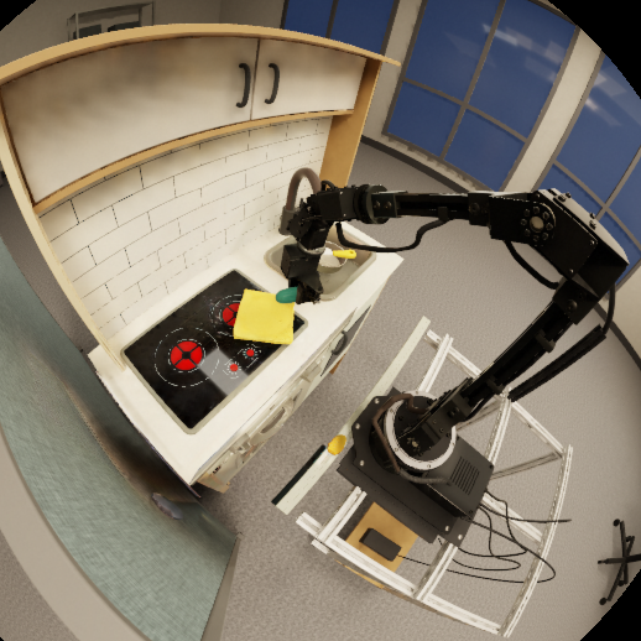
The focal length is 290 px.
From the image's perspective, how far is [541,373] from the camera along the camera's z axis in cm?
44.7

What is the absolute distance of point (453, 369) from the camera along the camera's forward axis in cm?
135.7

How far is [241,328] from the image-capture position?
457 mm

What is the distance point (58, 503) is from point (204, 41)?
45.5 centimetres

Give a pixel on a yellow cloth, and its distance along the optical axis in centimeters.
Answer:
(255, 314), 48.6 centimeters

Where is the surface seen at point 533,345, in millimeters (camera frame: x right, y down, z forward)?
(172, 18, 188)

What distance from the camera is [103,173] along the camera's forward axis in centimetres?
21.1

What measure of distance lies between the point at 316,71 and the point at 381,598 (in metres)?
1.448

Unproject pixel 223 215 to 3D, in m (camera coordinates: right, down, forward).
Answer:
(-0.174, -0.193, 0.486)

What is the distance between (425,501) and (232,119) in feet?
1.948

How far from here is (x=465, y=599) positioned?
0.687m

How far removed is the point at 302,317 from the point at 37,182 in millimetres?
444

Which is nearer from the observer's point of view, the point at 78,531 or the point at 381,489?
the point at 78,531

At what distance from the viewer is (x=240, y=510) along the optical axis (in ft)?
2.615

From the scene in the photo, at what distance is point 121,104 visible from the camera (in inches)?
6.97

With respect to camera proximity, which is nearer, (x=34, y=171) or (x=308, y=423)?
(x=34, y=171)

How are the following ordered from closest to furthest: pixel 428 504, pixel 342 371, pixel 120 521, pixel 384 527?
pixel 120 521, pixel 428 504, pixel 384 527, pixel 342 371

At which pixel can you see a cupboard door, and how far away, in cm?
(165, 77), 19.2 cm

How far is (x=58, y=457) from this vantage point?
6.99 inches
